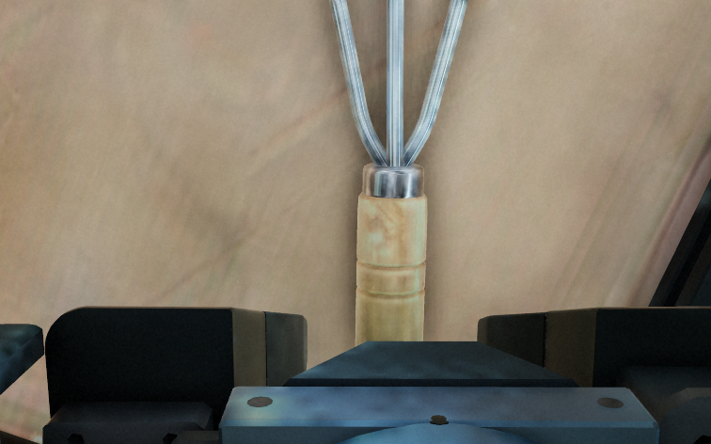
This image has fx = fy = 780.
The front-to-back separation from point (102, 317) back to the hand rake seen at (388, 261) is 65 mm.
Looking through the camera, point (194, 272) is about 202 mm away.
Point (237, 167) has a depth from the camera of 197 mm.
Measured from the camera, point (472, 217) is 200 mm away.
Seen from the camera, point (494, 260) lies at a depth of 202 mm.
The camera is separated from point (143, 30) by 190 mm.
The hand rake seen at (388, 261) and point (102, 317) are 80 mm apart.
